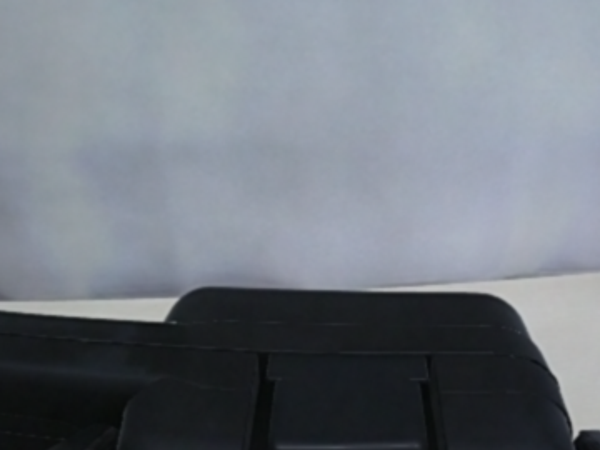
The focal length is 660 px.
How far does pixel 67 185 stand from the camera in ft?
1.233

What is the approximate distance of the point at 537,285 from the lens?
1.431 ft

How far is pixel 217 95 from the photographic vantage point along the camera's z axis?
0.347 meters

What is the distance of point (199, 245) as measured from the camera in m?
0.415

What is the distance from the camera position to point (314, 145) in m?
0.366

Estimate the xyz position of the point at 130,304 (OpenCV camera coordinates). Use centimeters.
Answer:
(-11.2, 5.2, 42.8)

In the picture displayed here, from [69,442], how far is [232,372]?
32 mm

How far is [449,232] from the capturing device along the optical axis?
1.350ft

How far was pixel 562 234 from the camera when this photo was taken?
1.399ft

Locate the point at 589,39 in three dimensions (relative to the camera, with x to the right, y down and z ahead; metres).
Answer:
(0.158, -0.102, 0.331)

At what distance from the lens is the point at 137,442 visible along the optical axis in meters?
0.104

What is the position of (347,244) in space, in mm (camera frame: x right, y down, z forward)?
(30, 12, 413)

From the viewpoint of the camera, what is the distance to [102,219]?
15.48 inches
